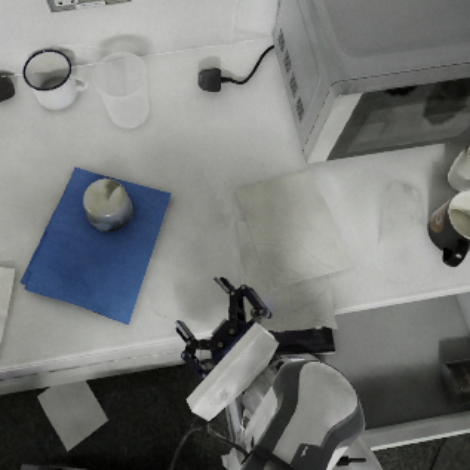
From the look of it, the microwave @ (389,34) is 77.9 centimeters from the camera.
For the white tissue sheet @ (289,245), the width is 15.4 centimeters.
The distance from the white tissue sheet @ (289,245) to the black mug @ (452,232) is 26.5 centimeters.
